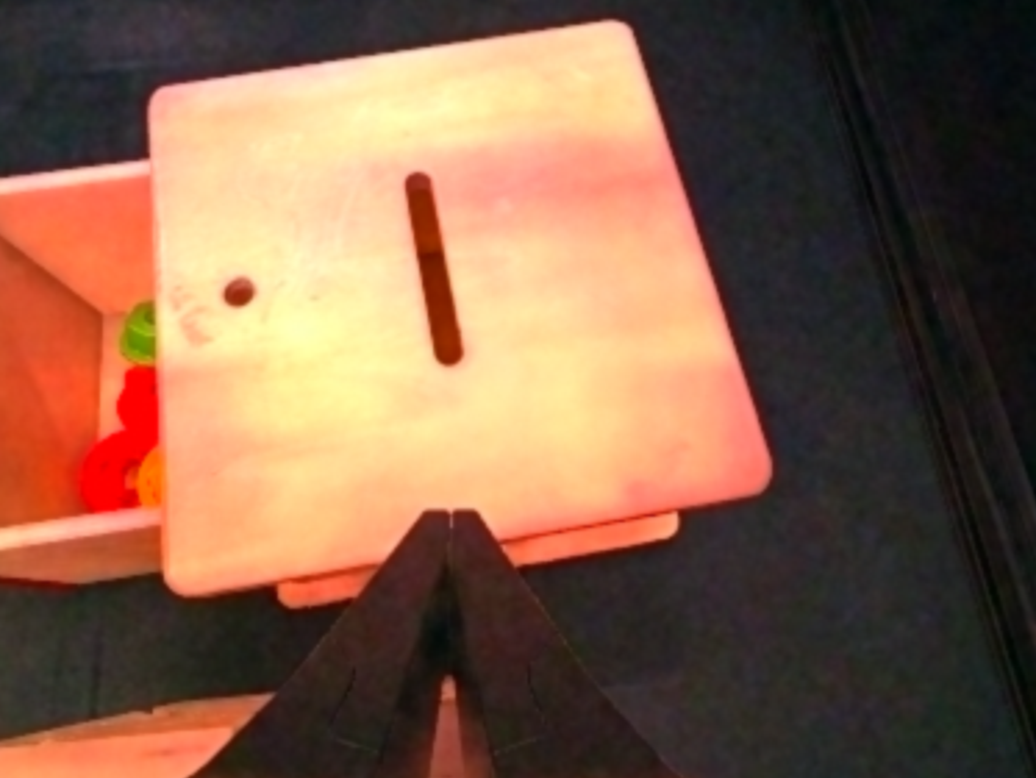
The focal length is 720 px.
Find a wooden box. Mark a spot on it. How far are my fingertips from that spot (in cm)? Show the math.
Where the fingertips would meet: at (449, 537), depth ≈ 11.8 cm
Wooden box: at (531, 226), depth ≈ 20.0 cm
Forward = object depth - fingertip depth = 20.0 - 11.8 = 8.2 cm
Right of the fingertips ≈ 2.1 cm
Down from the fingertips ≈ -6.6 cm
Distance = sqrt(forward^2 + right^2 + down^2) = sqrt(8.2^2 + 2.1^2 + (-6.6)^2) = 10.7 cm
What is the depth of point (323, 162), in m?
0.207
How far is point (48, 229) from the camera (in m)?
0.241
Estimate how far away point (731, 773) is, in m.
0.251
